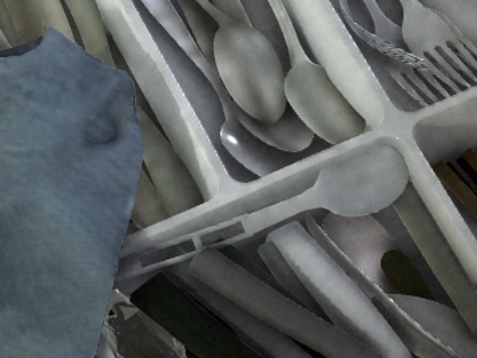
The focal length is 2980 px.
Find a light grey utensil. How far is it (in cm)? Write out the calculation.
Location: (311, 265)
Edge pixels: (323, 309), (355, 283)
Size in pixels = √((355 - 323)² + (309 - 283)²) = 41 px
Physical size ≈ 2.1 cm
Distance from the camera = focal length × physical size / size in pixels = 2980 × 2.1 / 41 = 152.6 cm
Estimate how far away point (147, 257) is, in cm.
149.1
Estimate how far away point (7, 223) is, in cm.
146.8
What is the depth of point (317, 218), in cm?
152.3
